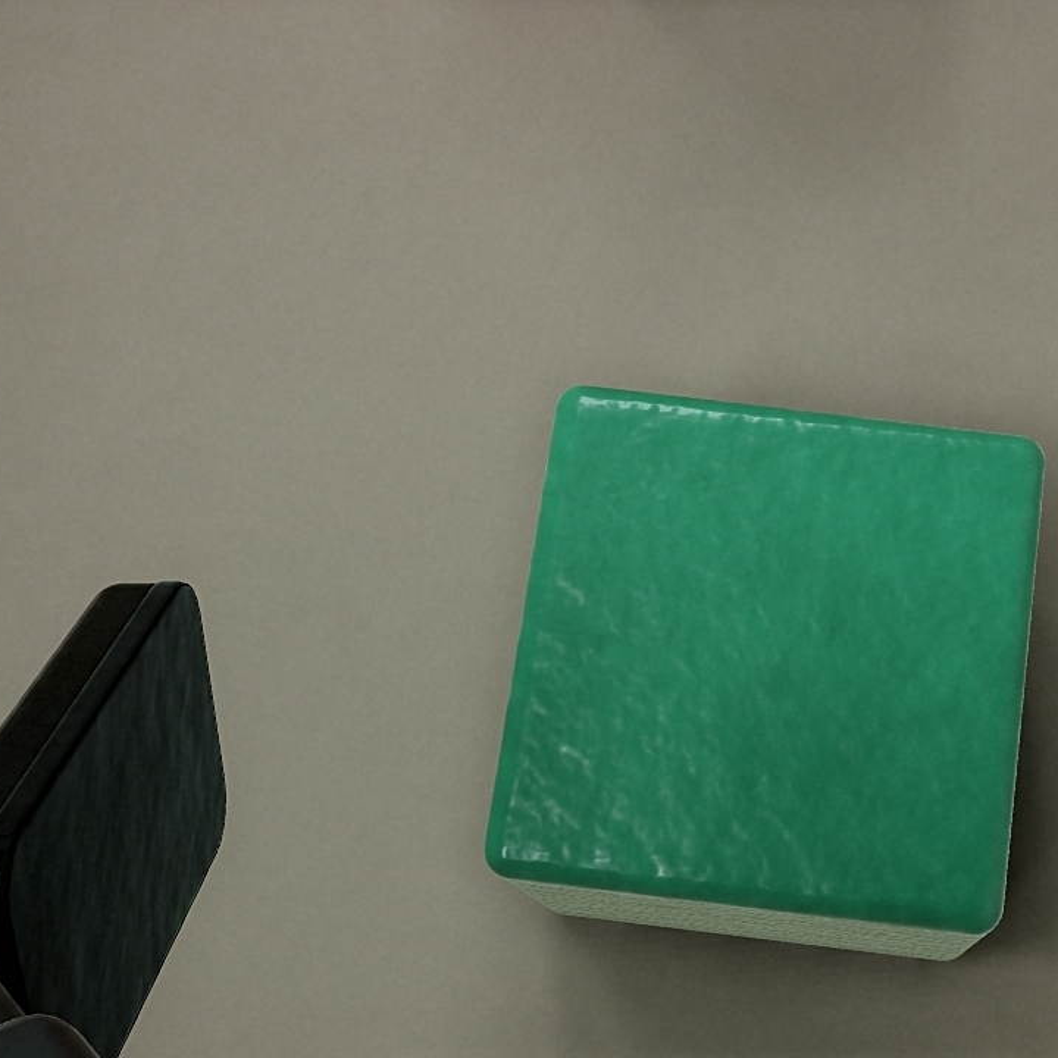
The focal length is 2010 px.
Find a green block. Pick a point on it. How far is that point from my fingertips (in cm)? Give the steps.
Where the fingertips would meet: at (792, 616), depth ≈ 16.0 cm
Green block: at (679, 713), depth ≈ 18.9 cm
Forward = object depth - fingertip depth = 18.9 - 16.0 = 2.9 cm
Right of the fingertips ≈ -1.1 cm
Down from the fingertips ≈ 1.0 cm
Straight-line distance = √(forward² + right² + down²) = √(2.9² + (-1.1)² + 1.0²) = 3.3 cm
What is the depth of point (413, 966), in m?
0.231
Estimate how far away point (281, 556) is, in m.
0.244
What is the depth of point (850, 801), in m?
0.187
